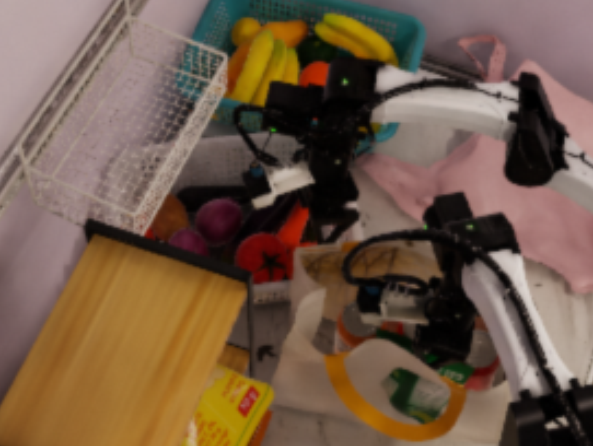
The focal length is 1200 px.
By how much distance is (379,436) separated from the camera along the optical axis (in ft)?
5.400

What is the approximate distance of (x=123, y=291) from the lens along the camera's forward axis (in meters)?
1.366

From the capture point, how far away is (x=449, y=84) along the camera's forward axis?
1.479 meters

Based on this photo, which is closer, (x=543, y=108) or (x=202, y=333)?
(x=202, y=333)

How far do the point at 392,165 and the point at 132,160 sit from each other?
396 millimetres

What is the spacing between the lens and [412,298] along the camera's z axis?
145.7 centimetres

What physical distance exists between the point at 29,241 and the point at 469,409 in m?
0.618

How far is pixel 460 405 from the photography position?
150.0 centimetres

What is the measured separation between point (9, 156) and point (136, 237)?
18.0 centimetres

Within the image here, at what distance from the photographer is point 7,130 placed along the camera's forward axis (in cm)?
139.5

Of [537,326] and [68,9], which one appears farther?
[68,9]

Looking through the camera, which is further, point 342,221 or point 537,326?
point 342,221

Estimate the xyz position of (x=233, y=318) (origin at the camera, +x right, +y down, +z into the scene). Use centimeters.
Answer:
(-7.1, 10.6, 135.0)

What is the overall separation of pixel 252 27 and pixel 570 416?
3.259 feet

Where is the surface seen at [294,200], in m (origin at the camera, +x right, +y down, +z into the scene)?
(-0.003, -0.034, 1.793)

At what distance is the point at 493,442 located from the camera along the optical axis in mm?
1634

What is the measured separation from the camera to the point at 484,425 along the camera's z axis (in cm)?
160.8
